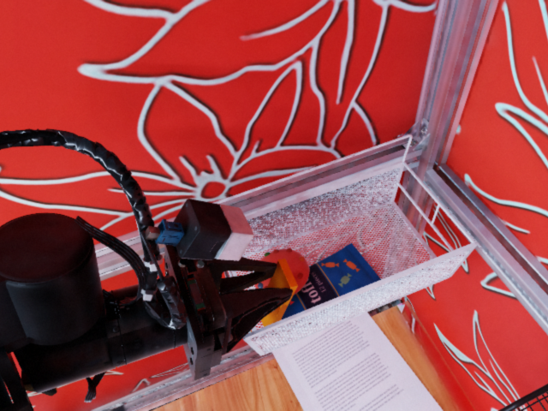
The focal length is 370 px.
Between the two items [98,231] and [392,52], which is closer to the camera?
[98,231]

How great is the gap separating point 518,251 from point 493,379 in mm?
285

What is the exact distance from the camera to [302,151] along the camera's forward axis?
42.3 centimetres

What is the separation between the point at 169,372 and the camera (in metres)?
0.767

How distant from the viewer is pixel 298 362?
0.719 m

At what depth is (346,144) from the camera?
439mm

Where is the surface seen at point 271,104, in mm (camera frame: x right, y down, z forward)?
(-3, -100, 360)

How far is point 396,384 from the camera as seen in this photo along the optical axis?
2.204 feet

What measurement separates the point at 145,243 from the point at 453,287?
1.658ft

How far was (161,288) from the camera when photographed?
0.808 feet

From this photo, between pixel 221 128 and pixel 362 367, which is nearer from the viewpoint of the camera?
pixel 221 128

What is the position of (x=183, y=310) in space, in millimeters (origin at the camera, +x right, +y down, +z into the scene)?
(-63, 73, 256)

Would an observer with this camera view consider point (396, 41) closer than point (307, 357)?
Yes

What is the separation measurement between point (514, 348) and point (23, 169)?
0.595 m

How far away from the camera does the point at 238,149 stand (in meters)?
0.389

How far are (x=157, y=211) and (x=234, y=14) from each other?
22.6 centimetres

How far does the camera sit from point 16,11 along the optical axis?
0.242m
